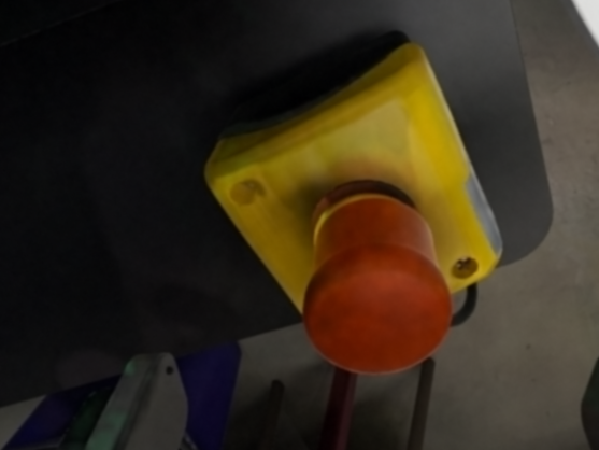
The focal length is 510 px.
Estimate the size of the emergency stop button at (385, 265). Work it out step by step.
Real size ≈ 4.6 cm
Endpoints: (364, 373), (398, 201)
Size in the image = √((398 − 364)² + (373 − 201)²) = 175 px
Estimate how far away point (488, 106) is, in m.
0.203
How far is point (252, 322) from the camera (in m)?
0.251
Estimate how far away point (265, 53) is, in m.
0.193
